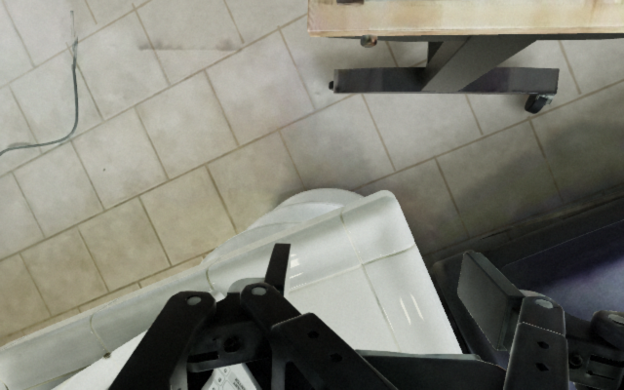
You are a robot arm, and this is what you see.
Find the distance between the surface at 517,29 and the camera. I need it in cm. Format: JSON
Answer:
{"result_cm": 50.0}
Determine the distance from the surface at 119,177 to the surface at 497,383. I need it in cm. Format: JSON
Answer:
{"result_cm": 153.9}
the depth at the surface at 596,148? I need it in cm. Format: JSON
Answer:
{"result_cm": 114.5}
Compare the depth of the surface at 211,326 and the surface at 377,262. Which is farther? Format: JSON
Answer:
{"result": "surface at 377,262"}
Is the surface at 414,302 nearer the camera than the surface at 119,177, or is it the reverse? Format: JSON
Answer:
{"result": "surface at 414,302"}
How far from the surface at 414,302 is the surface at 211,326? I need it in cm. Format: JSON
Answer:
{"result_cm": 28.6}
is the surface at 497,383 further away than 20 cm from cam
Format: JSON
Answer:
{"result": false}
